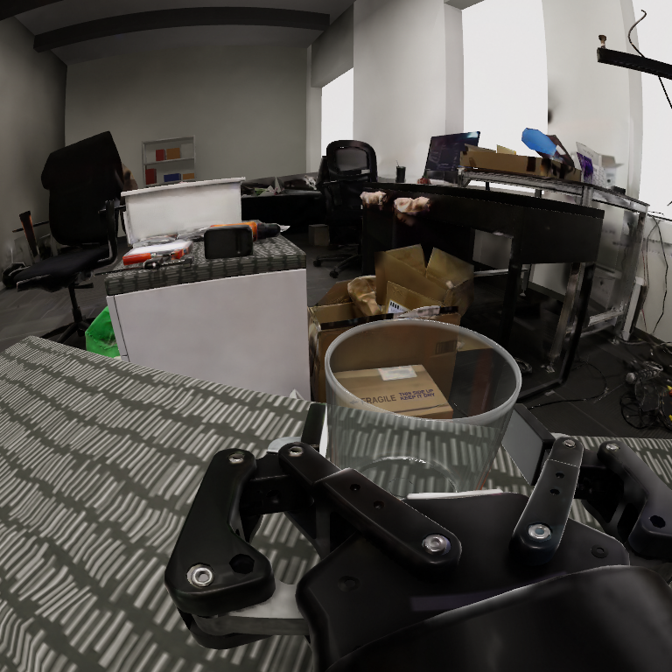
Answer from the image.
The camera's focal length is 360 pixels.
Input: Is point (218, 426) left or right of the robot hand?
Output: Left, as far as I can tell.
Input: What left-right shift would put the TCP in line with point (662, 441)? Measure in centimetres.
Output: About 22.5 centimetres to the right, I think.
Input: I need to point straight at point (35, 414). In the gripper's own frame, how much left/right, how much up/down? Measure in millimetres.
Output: Move 299 millimetres to the left and 42 millimetres down.
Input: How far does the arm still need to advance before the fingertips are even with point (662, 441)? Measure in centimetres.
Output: Point (662, 441) is 2.3 centimetres ahead.
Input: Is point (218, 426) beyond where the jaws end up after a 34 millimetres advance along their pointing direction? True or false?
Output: true
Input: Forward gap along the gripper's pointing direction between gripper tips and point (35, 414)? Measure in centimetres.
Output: 3.5 centimetres in the pointing direction.
